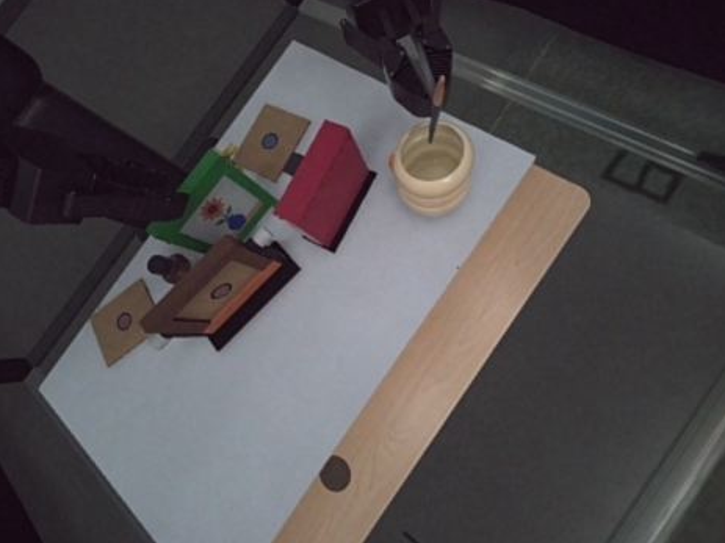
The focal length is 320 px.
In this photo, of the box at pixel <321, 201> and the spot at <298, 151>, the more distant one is the spot at <298, 151>.
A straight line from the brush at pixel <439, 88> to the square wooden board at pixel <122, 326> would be 632mm long.
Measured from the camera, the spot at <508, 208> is 473mm away.
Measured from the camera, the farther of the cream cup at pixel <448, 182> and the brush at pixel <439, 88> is the cream cup.
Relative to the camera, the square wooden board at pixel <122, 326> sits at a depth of 574mm.
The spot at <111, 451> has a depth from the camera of 540mm.
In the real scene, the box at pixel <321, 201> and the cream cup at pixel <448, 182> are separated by 165mm, point to point.
